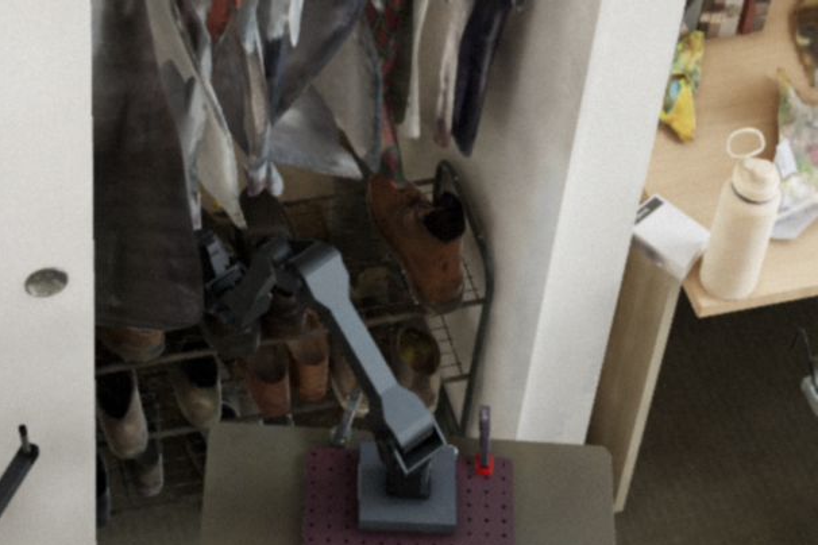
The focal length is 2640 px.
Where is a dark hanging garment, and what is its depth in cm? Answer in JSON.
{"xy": [473, 50], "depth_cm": 397.2}
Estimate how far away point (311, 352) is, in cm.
452.9
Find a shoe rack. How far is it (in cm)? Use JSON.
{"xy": [466, 404], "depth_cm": 459.9}
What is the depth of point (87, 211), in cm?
370.0
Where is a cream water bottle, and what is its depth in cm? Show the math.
Pixel: (732, 231)
Opposite edges: (710, 232), (766, 248)
Size in pixels = √((766 − 710)² + (248 − 232)²) = 58 px
Real size ≈ 8.9 cm
Depth = focal length × real size / size in pixels = 2640 × 8.9 / 58 = 405.1 cm
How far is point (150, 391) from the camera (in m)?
4.676
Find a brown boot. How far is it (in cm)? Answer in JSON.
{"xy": [400, 213], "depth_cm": 438.0}
